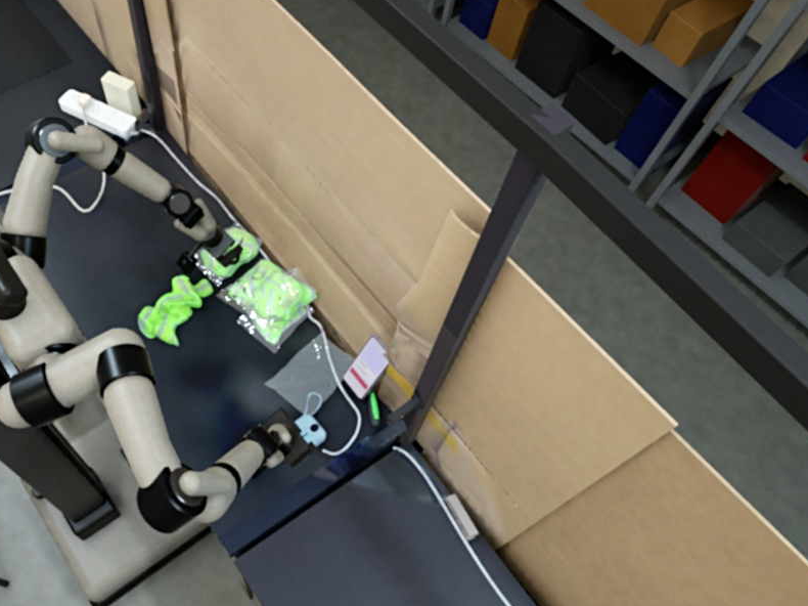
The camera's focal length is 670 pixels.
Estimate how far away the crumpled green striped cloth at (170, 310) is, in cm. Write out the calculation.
Physical span ≈ 16.2 cm
Opposite edges: (154, 336), (189, 282)
Span in the image = sqrt((189 - 154)^2 + (336 - 282)^2) = 64 px
Distance = focal length * physical span / span in the image = 670 * 16.2 / 64 = 169.6 cm
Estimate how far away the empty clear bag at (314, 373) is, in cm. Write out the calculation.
Physical span ≈ 18.4 cm
Opposite edges: (286, 400), (340, 349)
Span in the image = sqrt((340 - 286)^2 + (400 - 349)^2) = 74 px
Distance = focal length * physical span / span in the image = 670 * 18.4 / 74 = 166.6 cm
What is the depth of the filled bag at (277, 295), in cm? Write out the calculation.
Physical span ≈ 16.9 cm
Opposite edges: (252, 317), (303, 275)
Span in the image = sqrt((303 - 252)^2 + (317 - 275)^2) = 66 px
Distance = focal length * physical span / span in the image = 670 * 16.9 / 66 = 171.6 cm
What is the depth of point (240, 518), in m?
1.441
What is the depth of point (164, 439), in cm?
101.6
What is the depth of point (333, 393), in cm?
158.9
